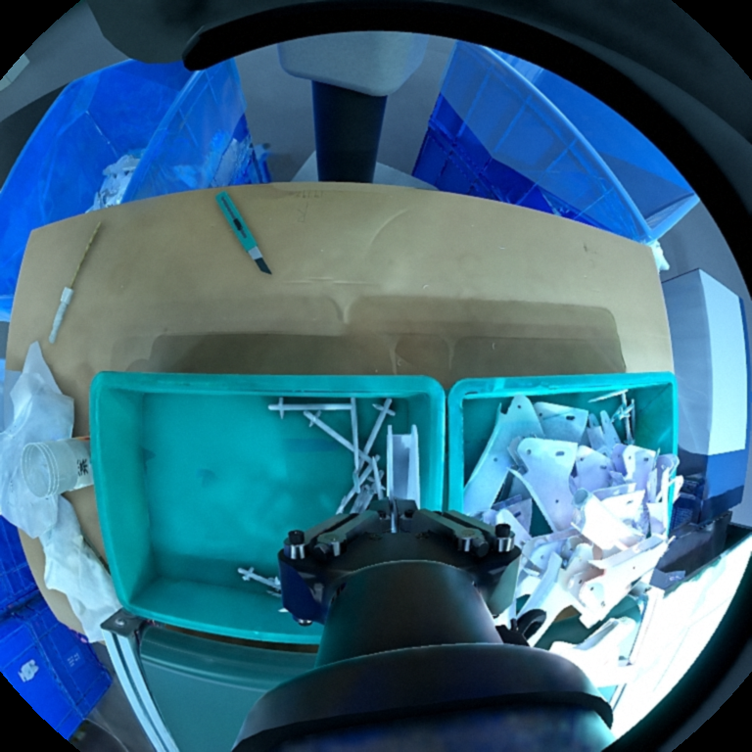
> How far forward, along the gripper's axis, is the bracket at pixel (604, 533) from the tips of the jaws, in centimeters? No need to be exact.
Close to 2 cm.
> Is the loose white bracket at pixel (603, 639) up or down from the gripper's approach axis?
For pointing at the loose white bracket at pixel (603, 639), the required vertical shift in the gripper frame is down.
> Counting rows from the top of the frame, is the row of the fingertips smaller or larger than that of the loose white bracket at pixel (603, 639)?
The row number is smaller for the fingertips.
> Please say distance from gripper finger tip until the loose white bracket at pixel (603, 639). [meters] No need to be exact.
roughly 0.32 m
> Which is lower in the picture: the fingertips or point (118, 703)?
Point (118, 703) is lower in the picture.
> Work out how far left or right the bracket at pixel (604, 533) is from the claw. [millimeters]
208 mm to the right to line up with the bracket at pixel (604, 533).
